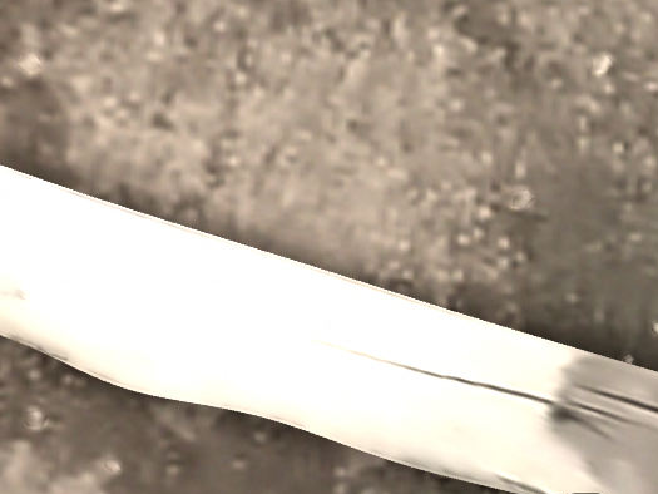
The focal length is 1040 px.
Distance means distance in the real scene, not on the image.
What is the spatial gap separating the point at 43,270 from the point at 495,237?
0.528 ft

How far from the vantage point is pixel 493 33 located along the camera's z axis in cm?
38.7

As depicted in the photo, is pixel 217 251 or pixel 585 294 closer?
pixel 217 251

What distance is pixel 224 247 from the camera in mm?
352

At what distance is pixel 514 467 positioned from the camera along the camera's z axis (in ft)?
1.132

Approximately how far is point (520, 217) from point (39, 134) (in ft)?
0.585

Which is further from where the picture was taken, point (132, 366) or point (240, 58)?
point (240, 58)

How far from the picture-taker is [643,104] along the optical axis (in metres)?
0.388

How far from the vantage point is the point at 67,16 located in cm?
37.9

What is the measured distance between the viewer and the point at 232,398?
342mm

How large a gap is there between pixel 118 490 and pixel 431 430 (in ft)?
0.374

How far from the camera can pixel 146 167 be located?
1.237ft

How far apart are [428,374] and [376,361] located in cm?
1.8

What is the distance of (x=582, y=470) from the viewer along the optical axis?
34.6 cm

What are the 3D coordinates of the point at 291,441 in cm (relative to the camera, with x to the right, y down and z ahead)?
(-1.3, 7.0, 37.3)

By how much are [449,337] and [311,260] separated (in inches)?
2.33

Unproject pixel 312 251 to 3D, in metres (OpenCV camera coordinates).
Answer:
(-0.006, 0.002, 0.378)

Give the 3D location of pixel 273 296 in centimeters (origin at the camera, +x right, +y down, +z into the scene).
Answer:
(-1.9, 1.7, 35.1)

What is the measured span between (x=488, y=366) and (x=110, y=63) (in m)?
0.174

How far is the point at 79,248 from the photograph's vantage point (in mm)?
346
